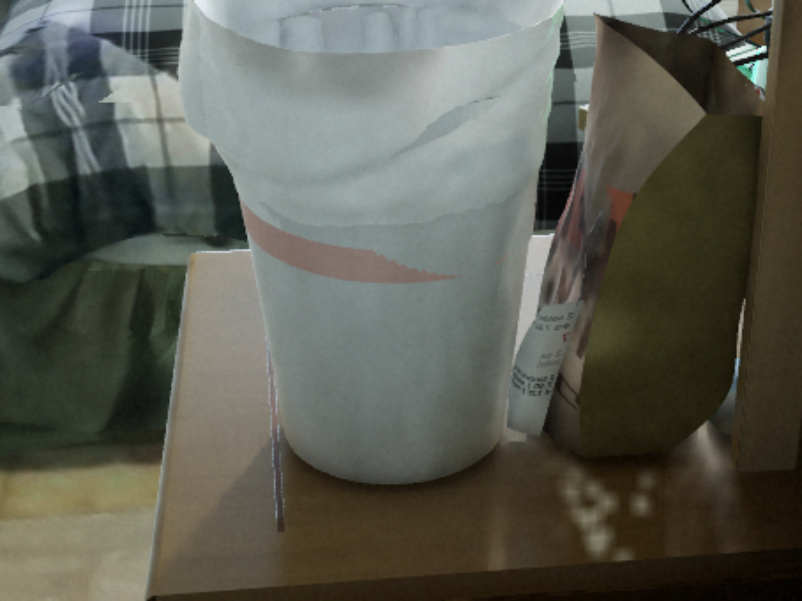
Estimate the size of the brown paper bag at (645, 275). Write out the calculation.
Real span ≈ 30.0 cm
Opposite edges: (604, 455), (700, 37)
Span in the image = √((700 − 604)² + (455 − 37)²) = 429 px
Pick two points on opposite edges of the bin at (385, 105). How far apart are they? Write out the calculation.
Real span ≈ 19.7 cm
Opposite edges: (234, 184), (533, 228)
Span in the image = √((533 − 234)² + (228 − 184)²) = 302 px
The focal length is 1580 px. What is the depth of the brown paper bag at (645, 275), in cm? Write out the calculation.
Distance = focal length × real span ÷ span in the image = 1580 × 30.0 ÷ 429 = 110.5 cm
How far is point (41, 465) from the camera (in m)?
2.654
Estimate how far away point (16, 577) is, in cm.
237.8
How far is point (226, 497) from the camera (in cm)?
106.2
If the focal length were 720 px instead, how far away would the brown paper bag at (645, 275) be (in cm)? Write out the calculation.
Distance = focal length × real span ÷ span in the image = 720 × 30.0 ÷ 429 = 50.3 cm
